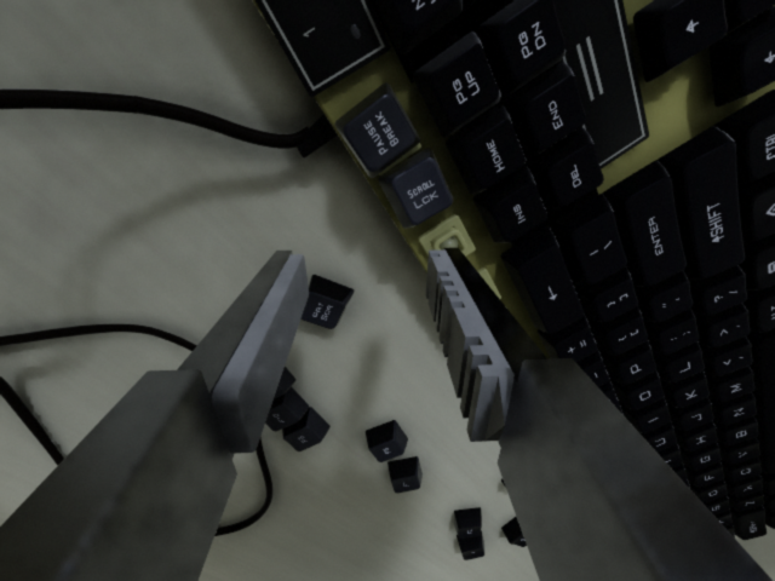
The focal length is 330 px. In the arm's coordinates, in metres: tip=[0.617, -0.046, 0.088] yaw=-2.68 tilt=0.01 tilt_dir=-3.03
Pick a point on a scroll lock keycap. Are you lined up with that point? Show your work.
Scroll lock keycap: pixel (425, 199)
Going straight down, the gripper lands at: (367, 217)
Error right in the picture ≈ 0.016 m
Error up in the picture ≈ 0.012 m
Picture right, in the arm's axes = (cos(yaw), sin(yaw)) = (cos(-2.68), sin(-2.68)) = (-0.895, -0.445)
Picture up, in the arm's axes = (-sin(yaw), cos(yaw)) = (0.445, -0.895)
Move = error right * picture right + error up * picture up = 0.016 * (-0.895, -0.445) + 0.012 * (0.445, -0.895) = (-0.009, -0.018) m
Target = tip + move = (0.617, -0.046) + (-0.009, -0.018) = (0.608, -0.064) m
Length of the move = sqrt((-0.009)^2 + (-0.018)^2) = 0.02012 m
Lined up (within 0.02 m)? 0.02012 >= 0.02, so no
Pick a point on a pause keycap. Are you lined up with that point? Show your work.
Pause keycap: pixel (368, 122)
Going straight down, the gripper lands at: (367, 217)
Error right in the picture ≈ 0.000 m
Error up in the picture ≈ 0.032 m
Picture right, in the arm's axes = (cos(yaw), sin(yaw)) = (cos(-2.68), sin(-2.68)) = (-0.895, -0.445)
Picture up, in the arm's axes = (-sin(yaw), cos(yaw)) = (0.445, -0.895)
Move = error right * picture right + error up * picture up = 0.000 * (-0.895, -0.445) + 0.032 * (0.445, -0.895) = (0.014, -0.029) m
Target = tip + move = (0.617, -0.046) + (0.014, -0.029) = (0.631, -0.075) m
Length of the move = sqrt(0.014^2 + (-0.029)^2) = 0.032 m
Lined up (within 0.02 m)? 0.032 >= 0.02, so no
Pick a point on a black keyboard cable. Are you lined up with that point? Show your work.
Black keyboard cable: pixel (90, 103)
Going straight down, the gripper lands at: (367, 217)
Error right in the picture ≈ -0.064 m
Error up in the picture ≈ 0.036 m
Picture right, in the arm's axes = (cos(yaw), sin(yaw)) = (cos(-2.68), sin(-2.68)) = (-0.895, -0.445)
Picture up, in the arm's axes = (-sin(yaw), cos(yaw)) = (0.445, -0.895)
Move = error right * picture right + error up * picture up = -0.064 * (-0.895, -0.445) + 0.036 * (0.445, -0.895) = (0.073, -0.004) m
Target = tip + move = (0.617, -0.046) + (0.073, -0.004) = (0.690, -0.050) m
Length of the move = sqrt(0.073^2 + (-0.004)^2) = 0.073 m
Lined up (within 0.02 m)? 0.073 >= 0.02, so no
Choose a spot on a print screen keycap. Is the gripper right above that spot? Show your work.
Print screen keycap: pixel (331, 295)
Going straight down, the gripper lands at: (367, 217)
Error right in the picture ≈ -0.015 m
Error up in the picture ≈ -0.028 m
Picture right, in the arm's axes = (cos(yaw), sin(yaw)) = (cos(-2.68), sin(-2.68)) = (-0.895, -0.445)
Picture up, in the arm's axes = (-sin(yaw), cos(yaw)) = (0.445, -0.895)
Move = error right * picture right + error up * picture up = -0.015 * (-0.895, -0.445) + (-0.028) * (0.445, -0.895) = (0.001, 0.032) m
Target = tip + move = (0.617, -0.046) + (0.001, 0.032) = (0.618, -0.014) m
Length of the move = sqrt(0.001^2 + 0.032^2) = 0.032 m
Lined up (within 0.02 m)? 0.032 >= 0.02, so no
